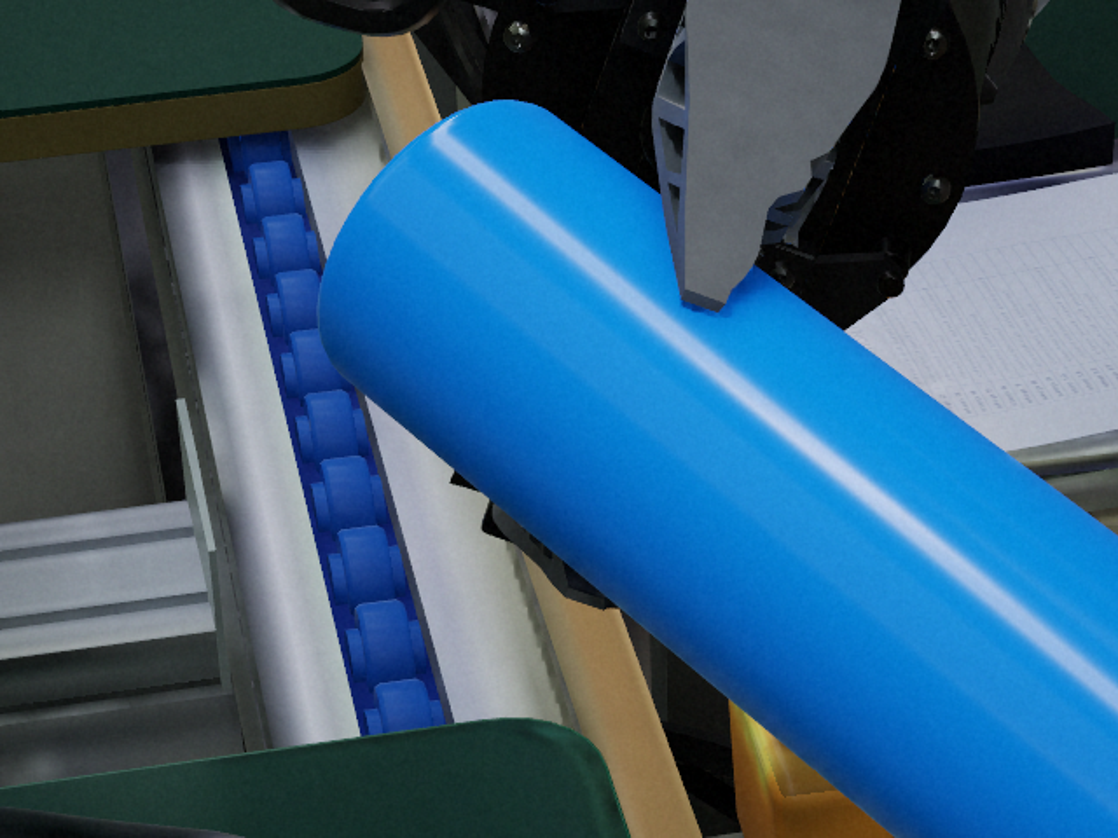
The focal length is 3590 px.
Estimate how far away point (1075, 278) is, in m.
1.146
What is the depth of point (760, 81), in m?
0.412
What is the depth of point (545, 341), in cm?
39.5
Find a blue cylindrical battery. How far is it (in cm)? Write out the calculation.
Location: (884, 576)
Edges: (720, 691), (936, 401)
Size in the image = √((936 − 720)² + (691 − 401)²) = 362 px
Real size ≈ 3.9 cm
Depth = focal length × real size / size in the image = 3590 × 3.9 / 362 = 38.7 cm
